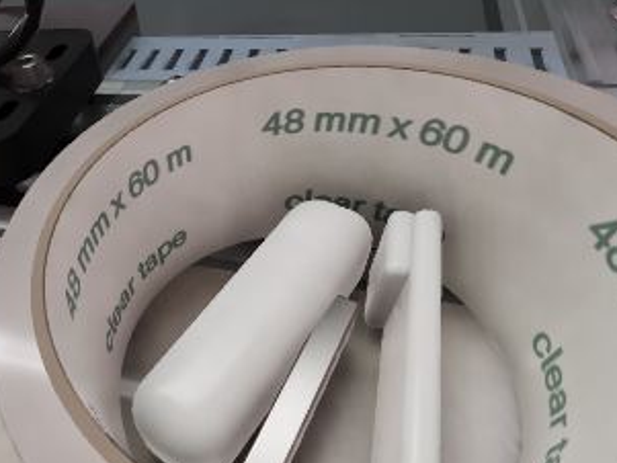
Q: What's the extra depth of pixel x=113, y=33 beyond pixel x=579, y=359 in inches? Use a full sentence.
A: Measured from the camera, pixel x=113, y=33 sits behind pixel x=579, y=359 by 4.3 inches.
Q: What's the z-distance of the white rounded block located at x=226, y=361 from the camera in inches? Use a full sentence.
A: In this image, the depth of the white rounded block located at x=226, y=361 is roughly 2.6 inches.
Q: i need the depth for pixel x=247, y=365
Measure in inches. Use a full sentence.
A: The estimated depth of pixel x=247, y=365 from the camera is 2.7 inches.
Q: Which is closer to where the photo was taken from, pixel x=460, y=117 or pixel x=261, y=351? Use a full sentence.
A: In the comparison between pixel x=460, y=117 and pixel x=261, y=351, the closer to the camera is pixel x=261, y=351.
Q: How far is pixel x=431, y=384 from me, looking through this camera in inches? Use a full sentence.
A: The estimated depth of pixel x=431, y=384 from the camera is 2.7 inches.
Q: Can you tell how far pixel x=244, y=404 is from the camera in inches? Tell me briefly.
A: Pixel x=244, y=404 is at a depth of 2.6 inches.
